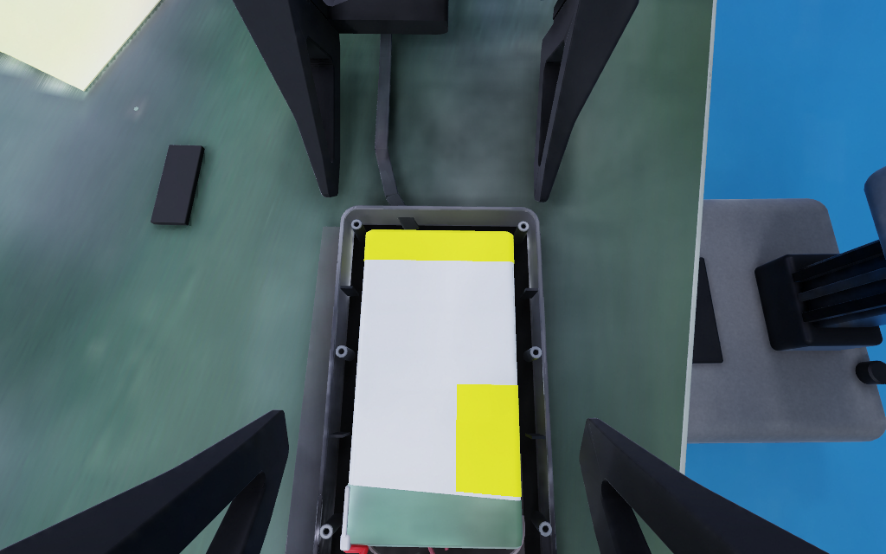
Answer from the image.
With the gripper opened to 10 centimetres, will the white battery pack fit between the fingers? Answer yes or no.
Yes
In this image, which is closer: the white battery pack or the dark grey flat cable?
white battery pack
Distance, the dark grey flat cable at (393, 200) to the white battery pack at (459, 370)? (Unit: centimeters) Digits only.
7.8
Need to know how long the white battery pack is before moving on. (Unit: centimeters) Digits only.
10.5
